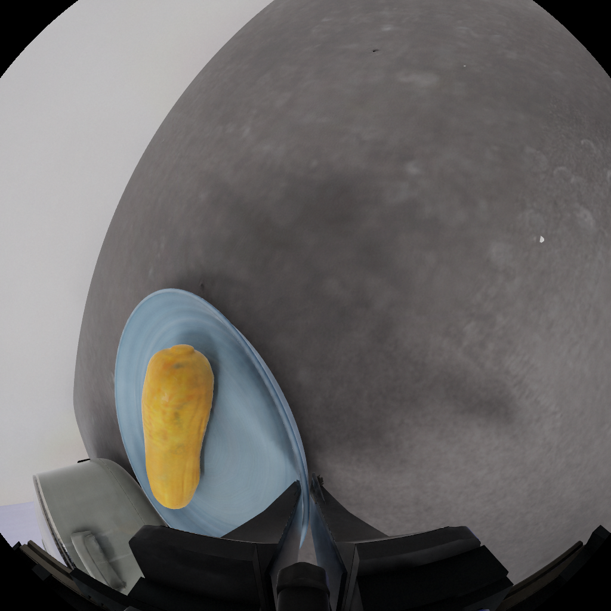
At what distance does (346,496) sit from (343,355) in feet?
0.261

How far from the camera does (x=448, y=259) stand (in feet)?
0.339

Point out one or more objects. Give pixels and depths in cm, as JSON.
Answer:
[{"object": "yellow vegetable", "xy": [187, 412], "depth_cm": 12.1}]

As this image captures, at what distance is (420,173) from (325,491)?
15.1 centimetres

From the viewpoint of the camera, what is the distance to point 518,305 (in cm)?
8.6

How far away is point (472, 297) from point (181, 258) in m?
0.203

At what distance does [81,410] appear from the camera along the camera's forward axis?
378 mm

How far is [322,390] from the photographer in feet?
0.420

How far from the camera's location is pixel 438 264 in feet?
0.346

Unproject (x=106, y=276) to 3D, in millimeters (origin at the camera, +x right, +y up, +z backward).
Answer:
(-283, 41, -297)

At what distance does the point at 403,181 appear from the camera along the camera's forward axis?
0.377ft

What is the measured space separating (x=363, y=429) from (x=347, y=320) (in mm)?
54

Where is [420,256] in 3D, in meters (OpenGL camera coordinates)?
(0.052, 0.022, -0.110)

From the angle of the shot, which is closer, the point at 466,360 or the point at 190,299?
the point at 466,360

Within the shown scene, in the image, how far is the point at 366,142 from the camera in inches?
4.94

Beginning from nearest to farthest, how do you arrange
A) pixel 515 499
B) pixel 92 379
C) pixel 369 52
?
pixel 515 499
pixel 369 52
pixel 92 379

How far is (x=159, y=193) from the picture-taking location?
235mm

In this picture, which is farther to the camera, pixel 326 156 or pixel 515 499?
pixel 326 156
